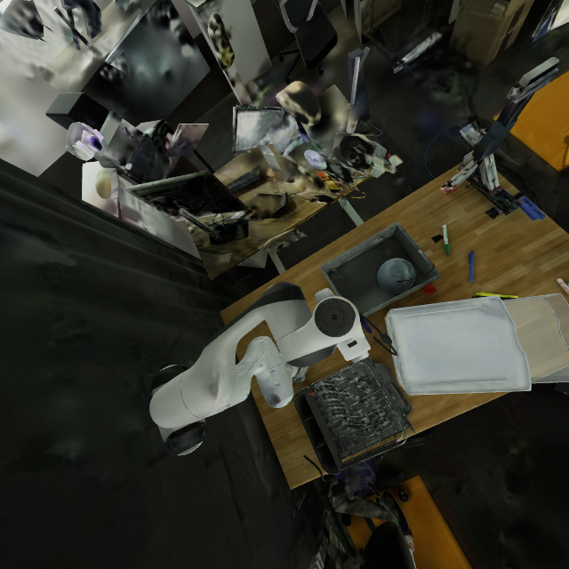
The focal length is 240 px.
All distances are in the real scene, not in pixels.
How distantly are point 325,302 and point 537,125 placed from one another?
251.5 centimetres

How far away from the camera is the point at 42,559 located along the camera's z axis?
0.415m

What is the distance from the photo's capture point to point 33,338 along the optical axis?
575 mm

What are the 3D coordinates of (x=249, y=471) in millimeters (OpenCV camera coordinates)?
(-144, 768, 972)

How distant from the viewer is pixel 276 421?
3.715ft

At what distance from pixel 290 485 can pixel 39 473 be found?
36.80 inches

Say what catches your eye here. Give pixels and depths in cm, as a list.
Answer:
- black dish rack (369, 455): 90.2 cm
- white box (501, 356): 68.5 cm
- bowl (392, 270): 101.8 cm

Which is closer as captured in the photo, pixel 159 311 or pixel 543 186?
pixel 159 311

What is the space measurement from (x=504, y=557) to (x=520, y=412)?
2.558 feet

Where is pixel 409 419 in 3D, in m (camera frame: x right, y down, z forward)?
(0.511, 0.551, 0.969)

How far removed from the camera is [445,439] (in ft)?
4.950

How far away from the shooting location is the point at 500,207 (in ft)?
3.341

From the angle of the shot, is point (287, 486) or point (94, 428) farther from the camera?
point (287, 486)

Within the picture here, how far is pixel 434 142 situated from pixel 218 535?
269.8 centimetres

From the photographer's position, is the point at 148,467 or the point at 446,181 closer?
the point at 148,467

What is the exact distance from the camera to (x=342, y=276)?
46.48 inches

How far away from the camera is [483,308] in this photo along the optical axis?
0.725 metres

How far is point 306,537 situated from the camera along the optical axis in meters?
1.062
